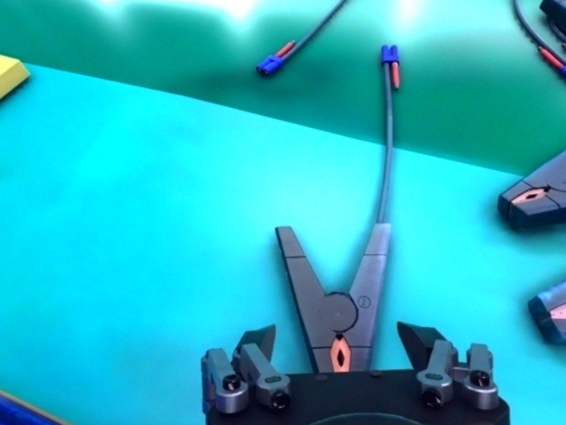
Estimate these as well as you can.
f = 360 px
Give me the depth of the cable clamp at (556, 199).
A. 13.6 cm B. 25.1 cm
B.
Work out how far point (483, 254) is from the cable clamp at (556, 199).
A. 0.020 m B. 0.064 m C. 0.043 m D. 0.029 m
B.
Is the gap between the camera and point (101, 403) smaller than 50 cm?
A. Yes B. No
A.
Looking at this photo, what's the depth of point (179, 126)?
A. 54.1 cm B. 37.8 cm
B.
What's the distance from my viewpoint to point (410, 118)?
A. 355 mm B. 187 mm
A.
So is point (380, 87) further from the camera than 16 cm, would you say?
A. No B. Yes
B.
